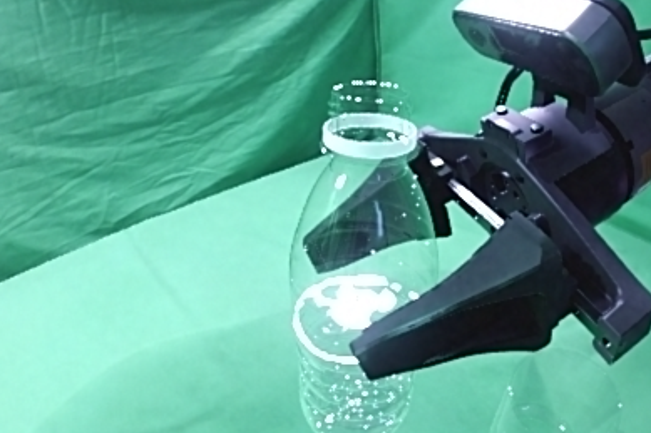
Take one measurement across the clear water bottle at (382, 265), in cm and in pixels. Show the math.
Actual span ~ 5.4 cm
Endpoints: (289, 265), (438, 265)
Apparent span = 438 - 289 = 149 px
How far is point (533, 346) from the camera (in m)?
0.136
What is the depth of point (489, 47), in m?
0.142
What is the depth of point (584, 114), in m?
0.134
